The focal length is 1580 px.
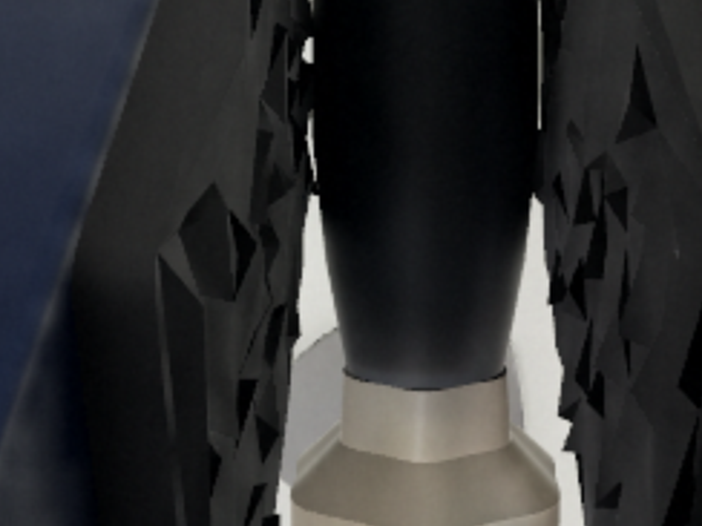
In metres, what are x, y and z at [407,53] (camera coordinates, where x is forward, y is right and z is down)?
(0.080, 0.003, -0.010)

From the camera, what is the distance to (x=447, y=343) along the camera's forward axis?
0.278 feet

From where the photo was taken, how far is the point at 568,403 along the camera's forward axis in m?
0.070

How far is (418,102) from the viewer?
8.0 centimetres

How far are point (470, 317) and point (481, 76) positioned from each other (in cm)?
1.3

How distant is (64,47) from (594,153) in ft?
0.074

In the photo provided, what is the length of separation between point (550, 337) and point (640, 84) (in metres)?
0.102

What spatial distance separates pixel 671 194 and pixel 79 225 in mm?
17

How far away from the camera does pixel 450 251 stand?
0.271 feet

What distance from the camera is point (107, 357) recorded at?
3.8 centimetres

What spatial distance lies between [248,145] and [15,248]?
0.020 meters

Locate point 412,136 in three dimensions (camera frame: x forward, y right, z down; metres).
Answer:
(0.081, 0.003, -0.006)

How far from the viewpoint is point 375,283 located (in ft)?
0.275

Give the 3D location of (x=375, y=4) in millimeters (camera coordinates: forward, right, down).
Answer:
(80, 1, -13)

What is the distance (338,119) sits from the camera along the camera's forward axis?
0.083 metres

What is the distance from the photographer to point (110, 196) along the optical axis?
4.0 cm

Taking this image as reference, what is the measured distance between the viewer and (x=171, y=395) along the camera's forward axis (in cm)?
3.9
